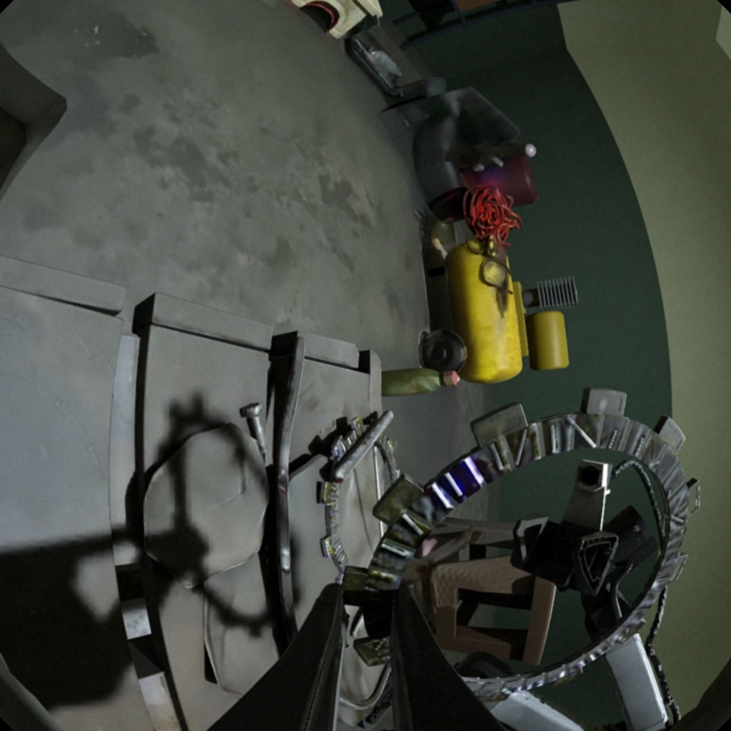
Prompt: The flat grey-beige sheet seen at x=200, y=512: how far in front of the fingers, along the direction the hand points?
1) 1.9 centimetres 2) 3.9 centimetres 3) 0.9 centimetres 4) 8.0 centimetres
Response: 2

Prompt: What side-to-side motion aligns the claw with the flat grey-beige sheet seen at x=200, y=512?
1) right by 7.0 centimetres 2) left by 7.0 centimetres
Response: 2

